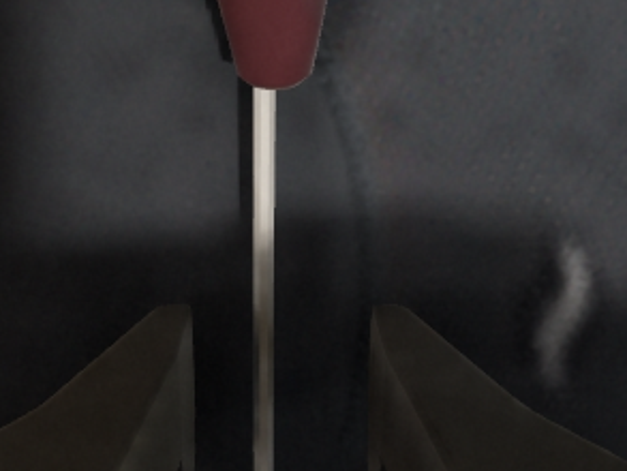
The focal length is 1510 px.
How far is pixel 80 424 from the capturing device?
9.2 cm

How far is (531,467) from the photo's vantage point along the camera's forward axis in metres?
0.084

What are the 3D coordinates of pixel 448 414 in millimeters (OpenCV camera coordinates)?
(8, 11, 95)

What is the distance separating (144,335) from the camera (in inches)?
4.58

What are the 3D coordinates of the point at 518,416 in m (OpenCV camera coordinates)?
(0.013, 0.011, 0.095)

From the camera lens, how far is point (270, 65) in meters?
0.116

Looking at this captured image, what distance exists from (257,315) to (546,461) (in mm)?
45

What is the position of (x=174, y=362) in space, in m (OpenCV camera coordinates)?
(-0.010, 0.009, 0.110)

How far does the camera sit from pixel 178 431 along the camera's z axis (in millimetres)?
114

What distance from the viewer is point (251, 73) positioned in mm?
117

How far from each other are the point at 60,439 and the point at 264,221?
0.125 feet

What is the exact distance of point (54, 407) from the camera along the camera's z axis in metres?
0.096

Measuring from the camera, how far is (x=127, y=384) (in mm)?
102

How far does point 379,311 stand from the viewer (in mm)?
125
